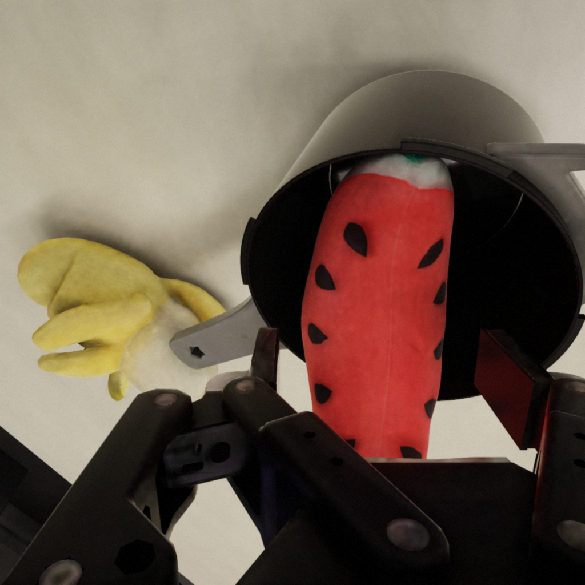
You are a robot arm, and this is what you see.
Prompt: Which sits closer to the camera, the point at <78, 204> or the point at <220, 353>, in this frame?
Response: The point at <220, 353>

Prompt: How far into the scene is the point at <147, 578>, counting from the camera?
Response: 2.7 inches

Prompt: What's the distance from my viewpoint to the point at <69, 153>?
Response: 10.1 inches

